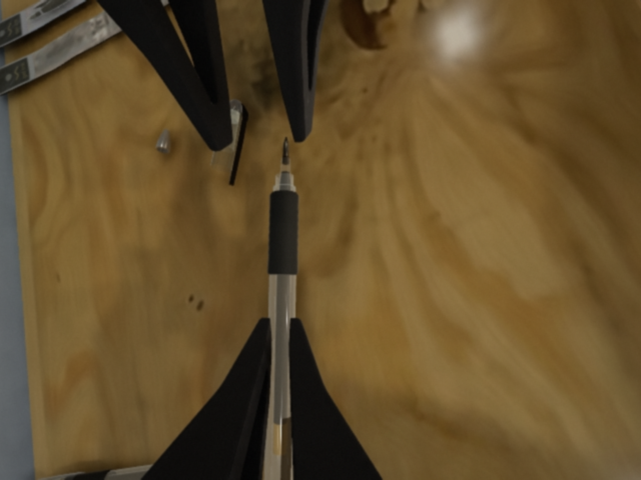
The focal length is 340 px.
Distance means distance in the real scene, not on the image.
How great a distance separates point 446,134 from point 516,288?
8.3cm

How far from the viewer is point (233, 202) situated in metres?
0.197

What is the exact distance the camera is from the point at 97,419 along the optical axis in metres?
0.194

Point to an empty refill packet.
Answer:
(20, 69)

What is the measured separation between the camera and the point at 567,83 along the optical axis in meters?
0.170

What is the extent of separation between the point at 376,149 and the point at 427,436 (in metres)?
0.143

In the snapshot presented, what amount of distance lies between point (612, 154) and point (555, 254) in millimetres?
52

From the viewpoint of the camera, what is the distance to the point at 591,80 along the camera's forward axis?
16.8 centimetres

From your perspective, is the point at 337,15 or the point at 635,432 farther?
the point at 337,15

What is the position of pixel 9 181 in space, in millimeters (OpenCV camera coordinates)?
(-234, -44, 237)

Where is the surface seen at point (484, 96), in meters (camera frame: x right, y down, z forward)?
(0.083, -0.073, 0.177)

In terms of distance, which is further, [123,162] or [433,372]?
[123,162]

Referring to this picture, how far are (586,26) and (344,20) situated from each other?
0.399 feet

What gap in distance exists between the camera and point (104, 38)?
0.779ft

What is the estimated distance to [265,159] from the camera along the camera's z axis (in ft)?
0.648

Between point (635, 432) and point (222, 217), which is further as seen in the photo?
point (222, 217)

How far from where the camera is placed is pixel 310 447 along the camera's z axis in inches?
2.37

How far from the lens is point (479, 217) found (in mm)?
169
